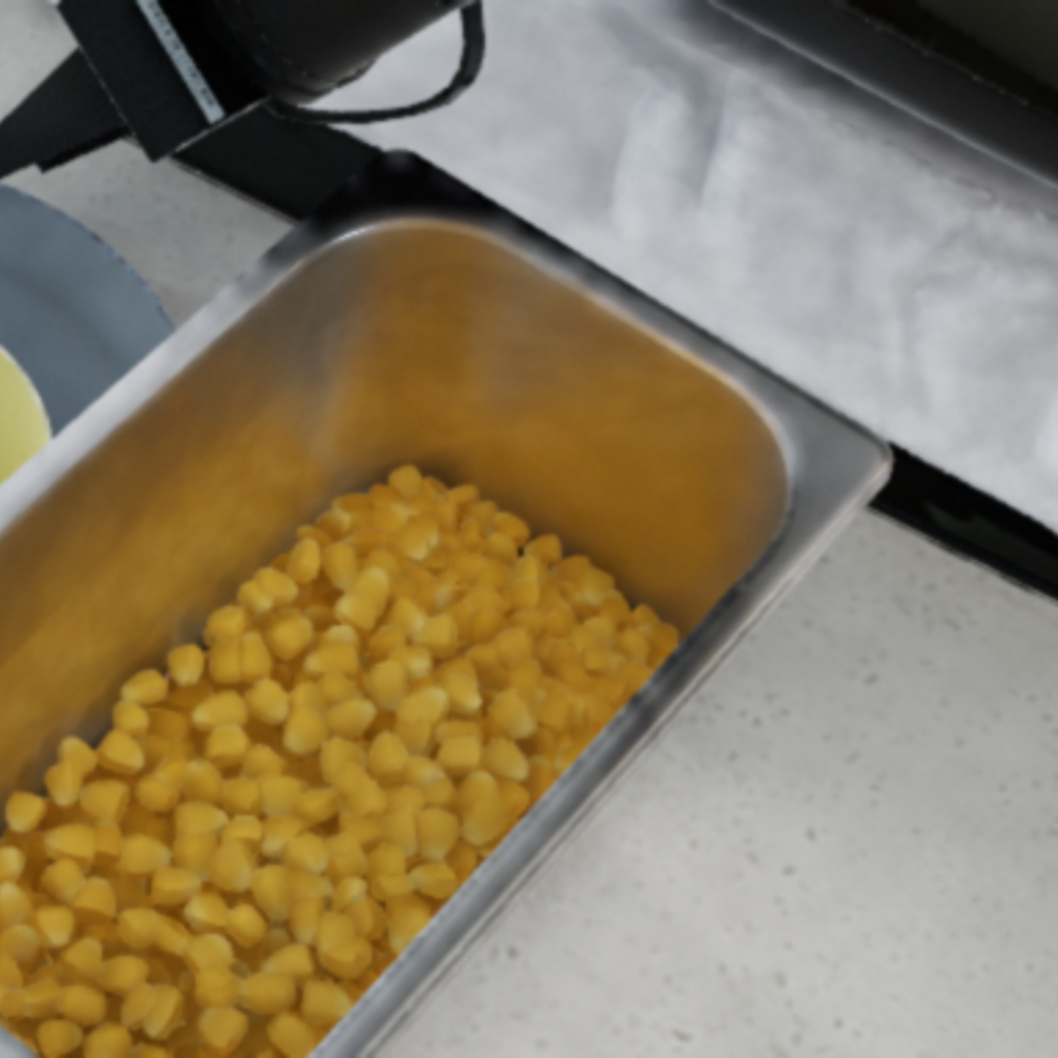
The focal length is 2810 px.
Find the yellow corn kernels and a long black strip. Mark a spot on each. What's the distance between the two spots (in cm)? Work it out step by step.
Yellow corn kernels: pixel (392, 712), depth ≈ 72.1 cm
Long black strip: pixel (1015, 544), depth ≈ 77.9 cm
Difference across the image ≈ 17.7 cm
Depth difference = 77.9 - 72.1 = 5.8 cm
Total distance = sqrt(difference across the image^2 + depth difference^2) = sqrt(17.7^2 + 5.8^2) = 18.6 cm
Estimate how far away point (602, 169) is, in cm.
84.9
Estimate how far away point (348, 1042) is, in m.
0.57
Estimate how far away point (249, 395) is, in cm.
70.6
